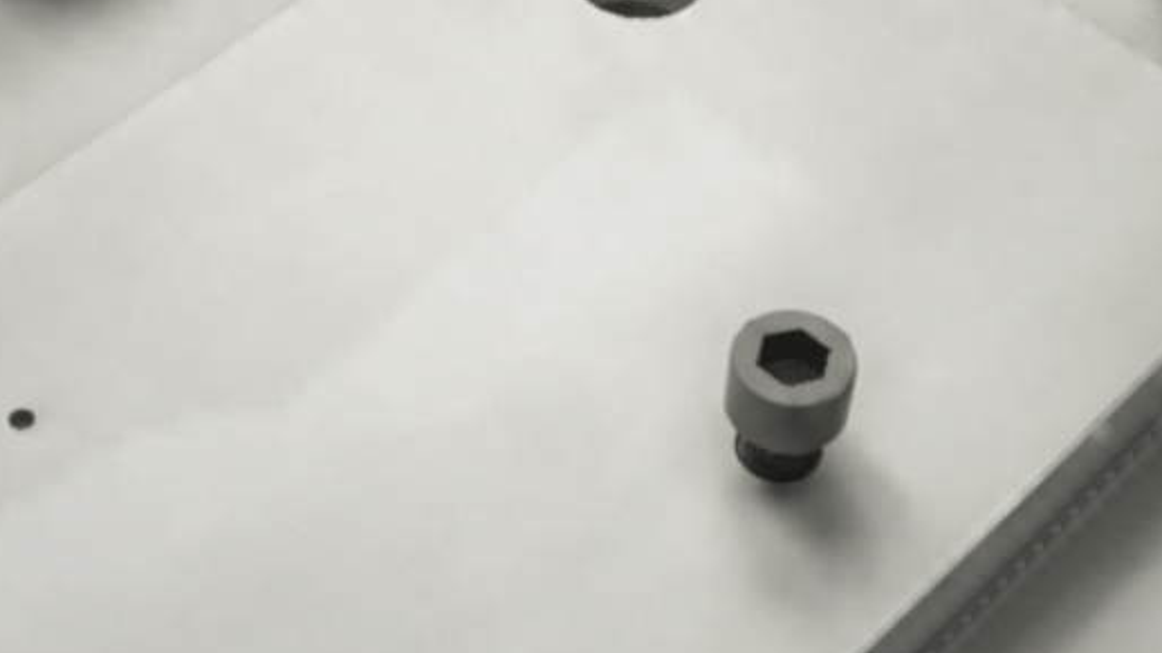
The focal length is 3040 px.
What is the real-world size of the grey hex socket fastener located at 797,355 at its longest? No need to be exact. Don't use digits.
Two centimetres.
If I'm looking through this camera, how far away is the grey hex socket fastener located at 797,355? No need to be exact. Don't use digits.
Thirty-one centimetres.
